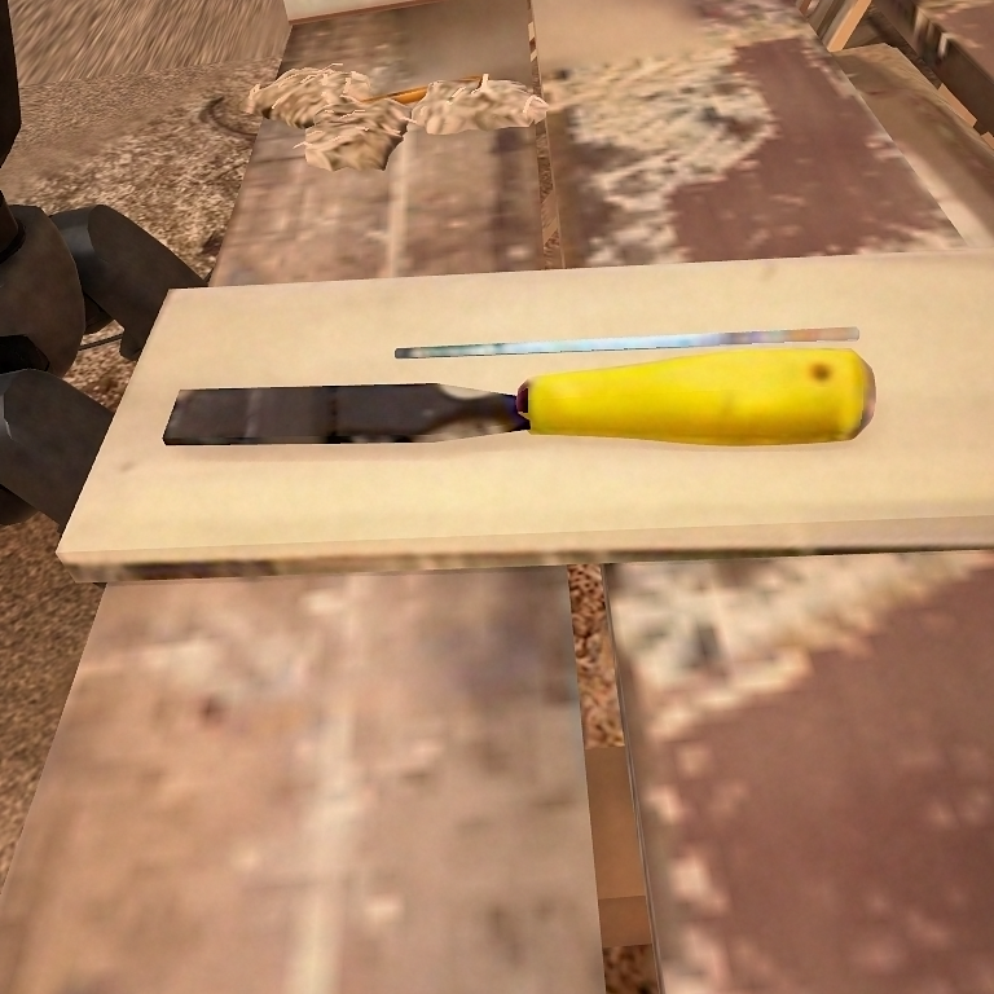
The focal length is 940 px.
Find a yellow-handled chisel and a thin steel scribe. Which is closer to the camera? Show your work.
Yellow-handled chisel: pixel (612, 400), depth ≈ 33.9 cm
Thin steel scribe: pixel (663, 343), depth ≈ 38.9 cm
Compare the depths: 33.9 < 38.9
Closer: yellow-handled chisel
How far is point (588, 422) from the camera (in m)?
0.343
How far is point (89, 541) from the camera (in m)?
0.345
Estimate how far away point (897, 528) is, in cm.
32.0
